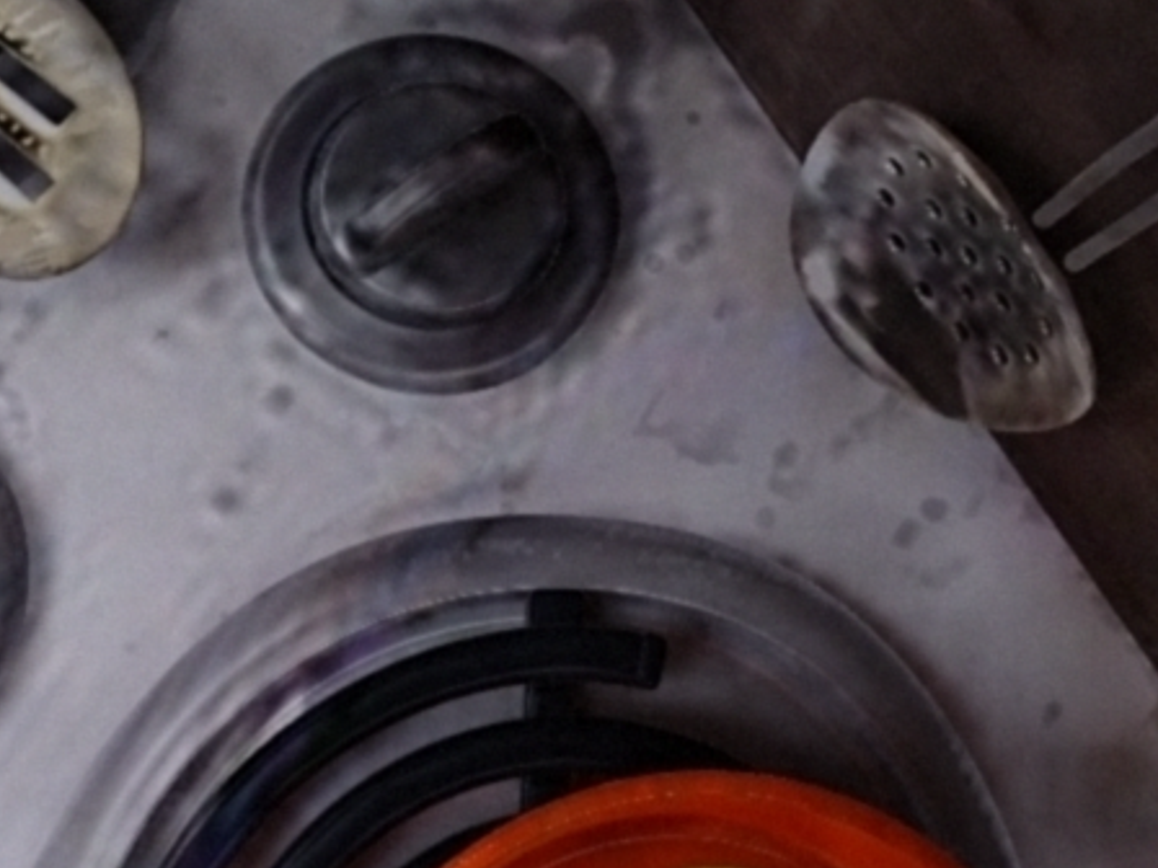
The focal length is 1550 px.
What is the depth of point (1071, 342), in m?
0.17
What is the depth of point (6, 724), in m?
0.20
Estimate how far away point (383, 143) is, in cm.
21.4
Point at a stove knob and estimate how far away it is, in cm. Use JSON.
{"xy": [451, 233], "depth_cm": 21.3}
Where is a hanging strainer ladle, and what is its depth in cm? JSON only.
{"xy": [843, 269], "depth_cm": 20.6}
